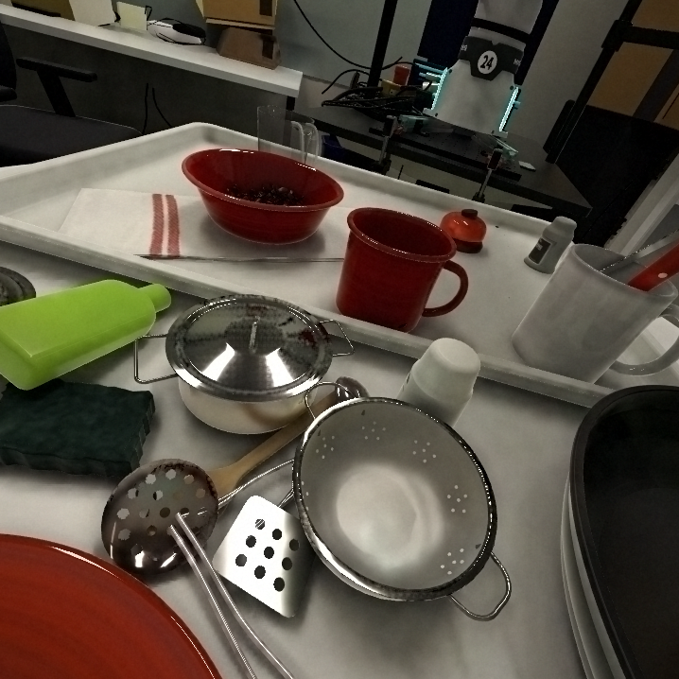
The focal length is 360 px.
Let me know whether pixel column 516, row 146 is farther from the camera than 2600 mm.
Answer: no
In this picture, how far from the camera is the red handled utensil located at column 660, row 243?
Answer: 277 mm
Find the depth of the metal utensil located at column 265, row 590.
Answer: 153 mm
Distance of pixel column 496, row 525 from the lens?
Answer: 158 mm
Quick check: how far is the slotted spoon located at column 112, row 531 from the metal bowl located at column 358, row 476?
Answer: 117 mm
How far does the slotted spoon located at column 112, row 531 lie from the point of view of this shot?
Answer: 155 mm
